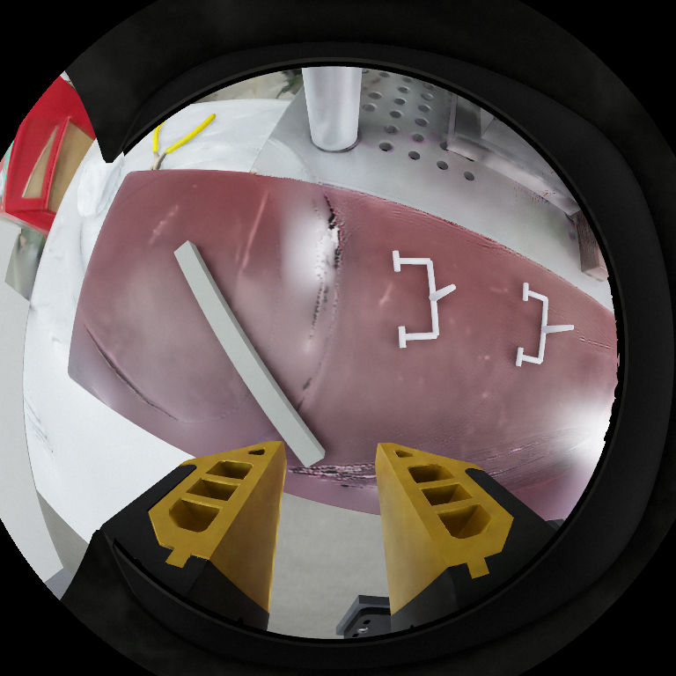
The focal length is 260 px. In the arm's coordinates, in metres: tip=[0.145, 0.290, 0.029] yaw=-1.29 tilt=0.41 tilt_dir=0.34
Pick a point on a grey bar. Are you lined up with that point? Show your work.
Grey bar: pixel (279, 413)
Going straight down, the gripper lands at: (334, 405)
Gap right in the image ≈ -0.034 m
Gap up in the image ≈ -0.004 m
Image right, in the arm's axes = (cos(yaw), sin(yaw)) = (cos(-1.29), sin(-1.29)) = (0.277, -0.961)
Image up, in the arm's axes = (-sin(yaw), cos(yaw)) = (0.961, 0.277)
Move = gap right * image right + gap up * image up = -0.034 * (0.277, -0.961) + (-0.004) * (0.961, 0.277) = (-0.013, 0.032) m
New position = tip + move = (0.145, 0.290) + (-0.013, 0.032) = (0.132, 0.322) m
Length of the move = sqrt((-0.013)^2 + 0.032^2) = 0.035 m
Lined up (within 0.02 m)? 0.035 >= 0.02, so no
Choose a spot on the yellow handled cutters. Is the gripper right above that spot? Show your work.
Yellow handled cutters: pixel (157, 158)
Going straight down, the gripper lands at: (334, 405)
Gap right in the image ≈ -0.249 m
Gap up in the image ≈ 0.294 m
Image right, in the arm's axes = (cos(yaw), sin(yaw)) = (cos(-1.29), sin(-1.29)) = (0.277, -0.961)
Image up, in the arm's axes = (-sin(yaw), cos(yaw)) = (0.961, 0.277)
Move = gap right * image right + gap up * image up = -0.249 * (0.277, -0.961) + 0.294 * (0.961, 0.277) = (0.214, 0.321) m
New position = tip + move = (0.145, 0.290) + (0.214, 0.321) = (0.359, 0.611) m
Length of the move = sqrt(0.214^2 + 0.321^2) = 0.386 m
Lined up (within 0.02 m)? 0.386 >= 0.02, so no
